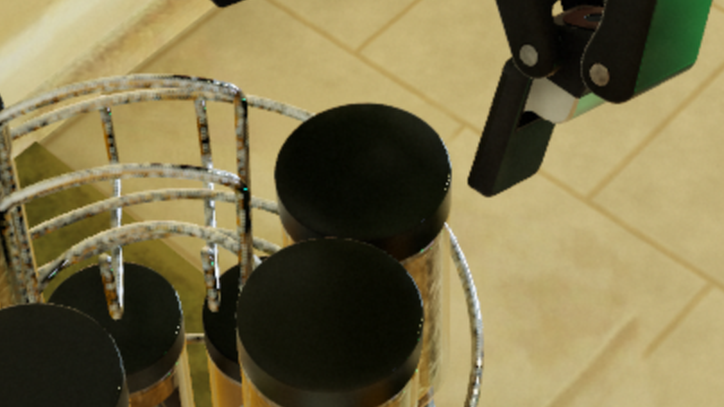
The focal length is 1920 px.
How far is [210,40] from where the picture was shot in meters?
2.030

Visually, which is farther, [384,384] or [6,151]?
[6,151]

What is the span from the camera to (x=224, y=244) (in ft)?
1.747

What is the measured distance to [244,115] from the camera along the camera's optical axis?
0.471m

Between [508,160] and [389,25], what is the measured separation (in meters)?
1.602

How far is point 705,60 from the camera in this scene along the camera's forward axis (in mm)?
2001

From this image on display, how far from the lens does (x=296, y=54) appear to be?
2015 mm

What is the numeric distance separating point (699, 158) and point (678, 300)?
0.587 ft

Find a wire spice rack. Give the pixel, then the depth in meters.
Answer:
[11, 233], 0.452 meters

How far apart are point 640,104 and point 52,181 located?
1568 mm

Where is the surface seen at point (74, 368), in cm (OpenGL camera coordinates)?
(-6.5, -3.7, -43.6)

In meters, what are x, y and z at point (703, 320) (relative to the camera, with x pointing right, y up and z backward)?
(0.320, -0.109, -1.793)

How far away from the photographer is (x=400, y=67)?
2.001 m

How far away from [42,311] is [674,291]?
1.418 m

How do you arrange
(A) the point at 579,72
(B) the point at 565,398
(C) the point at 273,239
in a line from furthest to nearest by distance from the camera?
1. (C) the point at 273,239
2. (B) the point at 565,398
3. (A) the point at 579,72

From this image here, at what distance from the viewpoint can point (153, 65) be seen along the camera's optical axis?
2.008m

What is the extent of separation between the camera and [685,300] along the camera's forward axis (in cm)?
180.8

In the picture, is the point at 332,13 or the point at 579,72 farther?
the point at 332,13
